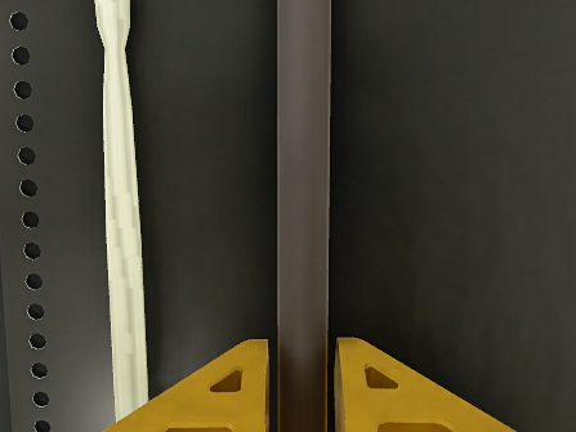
How far to the left or right of where the gripper is pointing is the long thin white strip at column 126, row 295 in mm? Answer in JSON. Count right as positive. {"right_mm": -32}
how far forward must the claw go to be level with the long thin white strip
(in mm) Answer in JSON. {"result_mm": 9}
